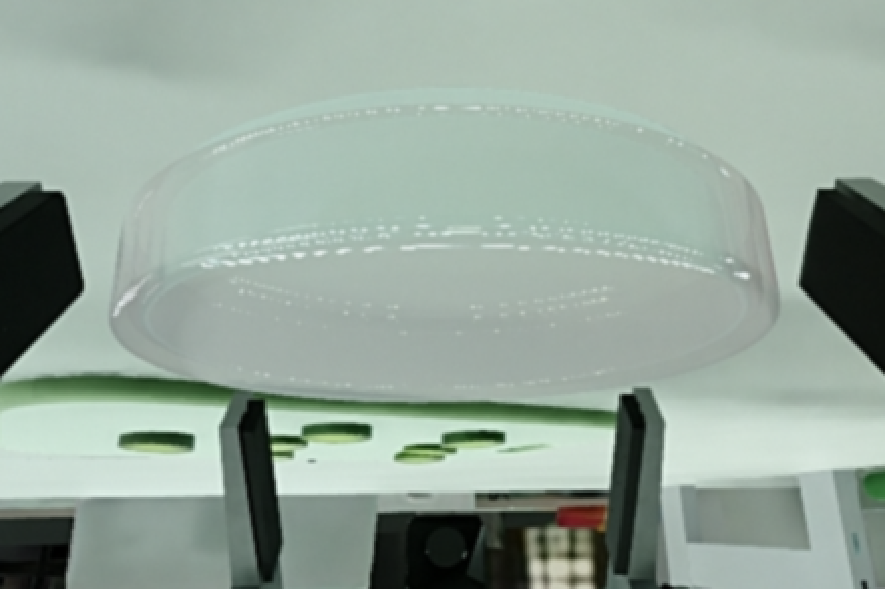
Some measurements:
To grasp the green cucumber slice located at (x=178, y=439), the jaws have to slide left.
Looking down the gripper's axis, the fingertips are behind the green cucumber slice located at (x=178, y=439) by 19.0 centimeters.
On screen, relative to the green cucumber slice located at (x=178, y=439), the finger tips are higher.
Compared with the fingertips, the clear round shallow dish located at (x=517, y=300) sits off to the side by 1.0 centimeters right.
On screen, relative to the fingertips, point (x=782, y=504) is lower.
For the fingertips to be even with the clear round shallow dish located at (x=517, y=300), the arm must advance 1.0 centimeters.
